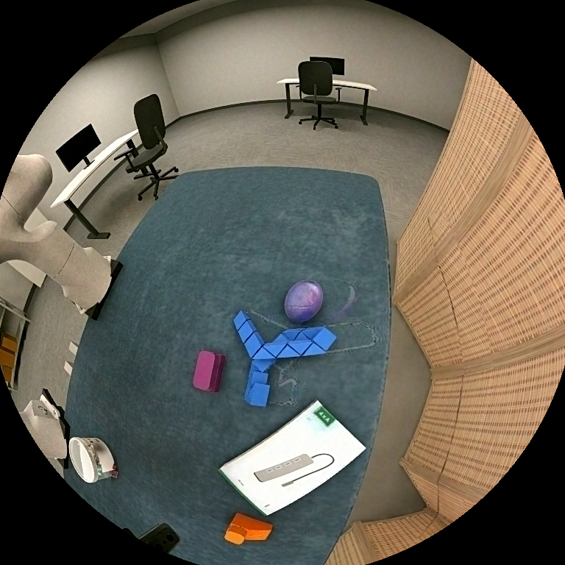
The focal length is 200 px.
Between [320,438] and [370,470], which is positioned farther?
[370,470]

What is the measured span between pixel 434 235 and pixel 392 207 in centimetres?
95.0

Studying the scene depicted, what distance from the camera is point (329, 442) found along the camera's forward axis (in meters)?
0.22

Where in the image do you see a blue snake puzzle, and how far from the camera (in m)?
(268, 354), 0.255 m

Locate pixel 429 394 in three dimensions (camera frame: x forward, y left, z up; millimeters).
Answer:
(781, -800, -611)

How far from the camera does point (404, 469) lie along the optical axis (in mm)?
614

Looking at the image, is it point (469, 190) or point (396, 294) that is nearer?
point (469, 190)

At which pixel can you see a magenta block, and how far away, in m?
(207,366), 0.272 m

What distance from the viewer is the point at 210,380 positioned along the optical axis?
263mm

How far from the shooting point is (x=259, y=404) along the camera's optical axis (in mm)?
247

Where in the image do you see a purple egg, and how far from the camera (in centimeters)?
(299, 298), 29.7 centimeters

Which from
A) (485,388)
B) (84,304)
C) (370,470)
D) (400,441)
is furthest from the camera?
(400,441)

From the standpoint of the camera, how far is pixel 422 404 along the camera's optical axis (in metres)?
0.79

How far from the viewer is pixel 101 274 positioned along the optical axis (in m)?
0.37

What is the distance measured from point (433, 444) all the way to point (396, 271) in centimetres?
101.3

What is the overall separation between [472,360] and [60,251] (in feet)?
4.55

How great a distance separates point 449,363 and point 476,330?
0.29m

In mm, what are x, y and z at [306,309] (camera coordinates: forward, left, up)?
(296, -35, -40)

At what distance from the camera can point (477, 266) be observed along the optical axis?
0.46m

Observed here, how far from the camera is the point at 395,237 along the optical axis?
1330mm
